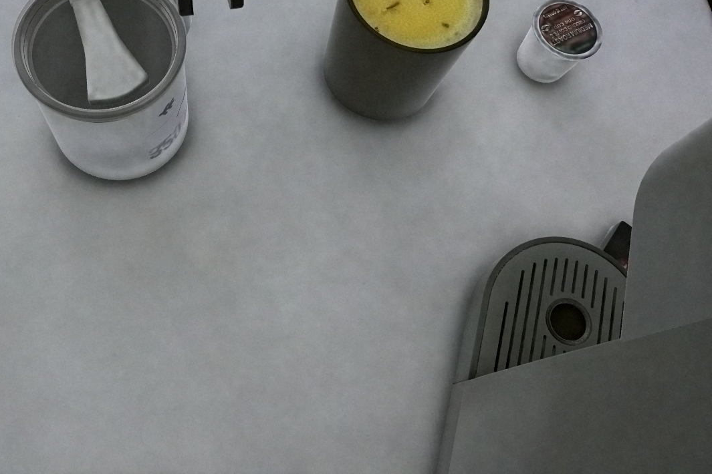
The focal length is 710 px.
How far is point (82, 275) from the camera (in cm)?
43.8
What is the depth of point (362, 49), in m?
0.427
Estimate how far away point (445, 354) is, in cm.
44.2
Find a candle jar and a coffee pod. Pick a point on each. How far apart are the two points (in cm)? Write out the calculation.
Candle jar: at (380, 53), depth ≈ 41.7 cm
Coffee pod: at (581, 33), depth ≈ 49.1 cm
Gap across the image ≈ 15.0 cm
Depth gap = 49.1 − 41.7 = 7.4 cm
Straight-line distance = √(gap across the image² + depth gap²) = √(15.0² + 7.4²) = 16.7 cm
